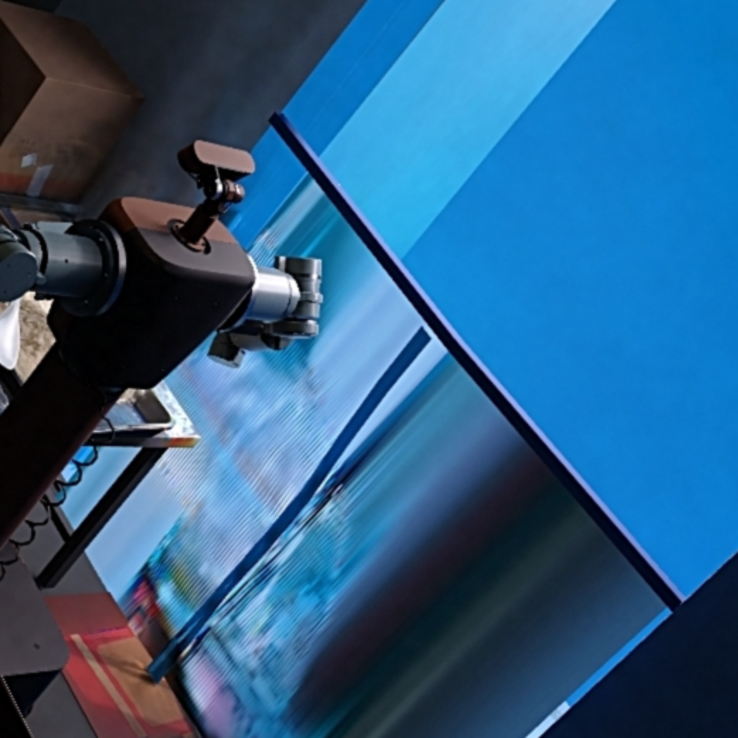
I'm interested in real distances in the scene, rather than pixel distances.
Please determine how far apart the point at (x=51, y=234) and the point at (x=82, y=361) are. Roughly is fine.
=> 0.3 m.
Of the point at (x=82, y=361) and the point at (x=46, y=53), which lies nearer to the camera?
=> The point at (x=82, y=361).
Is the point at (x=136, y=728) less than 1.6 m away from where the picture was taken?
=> No.
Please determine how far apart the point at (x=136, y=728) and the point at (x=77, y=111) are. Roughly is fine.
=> 1.4 m.
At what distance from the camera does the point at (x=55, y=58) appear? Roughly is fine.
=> 3.7 m.
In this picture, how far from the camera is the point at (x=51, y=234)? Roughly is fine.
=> 2.6 m.
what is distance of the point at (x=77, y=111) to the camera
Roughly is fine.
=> 3.8 m.
